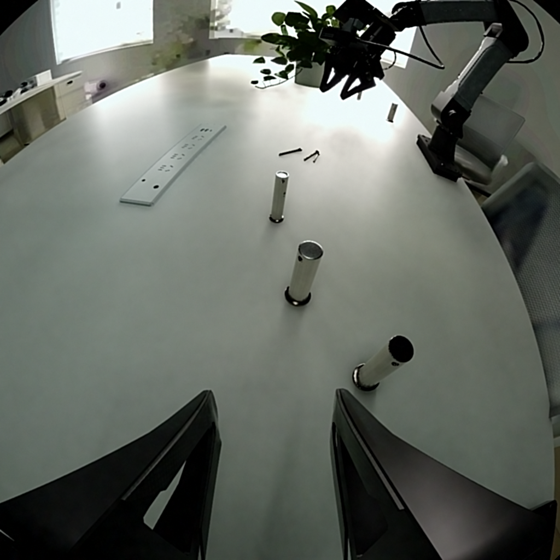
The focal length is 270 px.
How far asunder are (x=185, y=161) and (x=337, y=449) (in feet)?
1.413

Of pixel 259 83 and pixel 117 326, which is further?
pixel 259 83

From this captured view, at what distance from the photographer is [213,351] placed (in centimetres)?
21.6

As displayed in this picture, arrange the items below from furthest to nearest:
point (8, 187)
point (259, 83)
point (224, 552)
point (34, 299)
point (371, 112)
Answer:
1. point (259, 83)
2. point (371, 112)
3. point (8, 187)
4. point (34, 299)
5. point (224, 552)

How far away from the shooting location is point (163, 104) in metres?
0.600

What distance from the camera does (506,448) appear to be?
17.0cm

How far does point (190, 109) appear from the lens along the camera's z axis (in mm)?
570

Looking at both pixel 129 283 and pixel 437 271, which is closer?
pixel 129 283

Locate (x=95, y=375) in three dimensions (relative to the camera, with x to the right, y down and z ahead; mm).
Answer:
(-158, 82, 184)

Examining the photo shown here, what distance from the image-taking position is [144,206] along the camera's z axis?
0.318 meters

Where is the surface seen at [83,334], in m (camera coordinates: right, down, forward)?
(-0.184, 0.052, 0.204)

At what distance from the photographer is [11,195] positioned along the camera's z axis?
0.321m

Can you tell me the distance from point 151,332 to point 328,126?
585mm

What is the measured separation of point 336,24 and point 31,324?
125.0 centimetres

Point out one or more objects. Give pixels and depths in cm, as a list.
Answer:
- green potted plant (299, 47): 70.2 cm
- silver metal pin (304, 269): 21.4 cm
- long white strip (157, 185): 34.1 cm

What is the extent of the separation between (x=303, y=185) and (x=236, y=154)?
139 millimetres

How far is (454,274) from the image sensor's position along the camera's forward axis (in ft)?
1.012

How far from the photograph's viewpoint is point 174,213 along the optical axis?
0.314 meters
